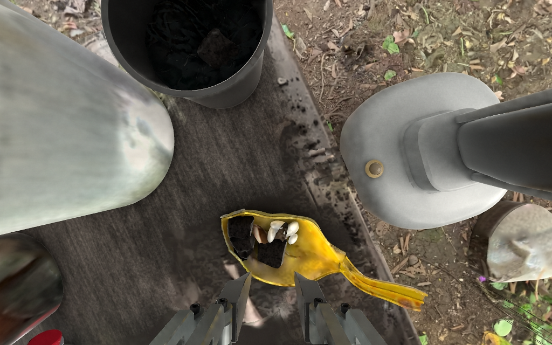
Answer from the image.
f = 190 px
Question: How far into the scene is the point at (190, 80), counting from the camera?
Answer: 195 millimetres from the camera.

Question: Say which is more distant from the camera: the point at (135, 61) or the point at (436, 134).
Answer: The farther one is the point at (436, 134).

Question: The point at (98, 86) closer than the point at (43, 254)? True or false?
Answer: True

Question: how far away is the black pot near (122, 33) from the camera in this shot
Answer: Its depth is about 169 millimetres.

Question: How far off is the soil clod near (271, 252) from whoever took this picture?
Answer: 226 millimetres, roughly.

